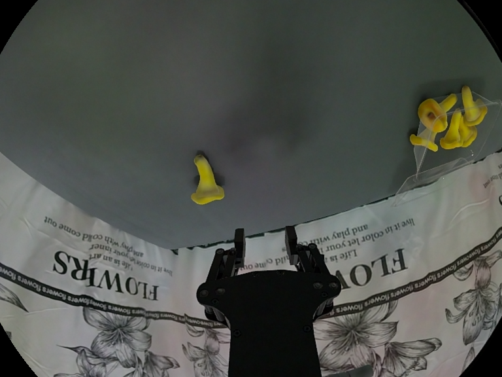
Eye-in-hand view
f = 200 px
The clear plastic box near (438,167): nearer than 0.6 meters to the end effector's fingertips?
yes
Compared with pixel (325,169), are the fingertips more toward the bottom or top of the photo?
The fingertips are closer to the bottom edge than pixel (325,169).
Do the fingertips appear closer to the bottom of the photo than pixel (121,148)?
Yes.
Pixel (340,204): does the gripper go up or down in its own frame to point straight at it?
Move down.
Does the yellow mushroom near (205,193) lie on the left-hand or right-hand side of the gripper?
Hmm, left.
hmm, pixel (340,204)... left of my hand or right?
Right, as far as I can tell.
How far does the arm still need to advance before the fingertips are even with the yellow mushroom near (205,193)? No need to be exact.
6 centimeters in the pointing direction.
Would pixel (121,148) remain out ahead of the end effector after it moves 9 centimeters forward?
no
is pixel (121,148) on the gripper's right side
no
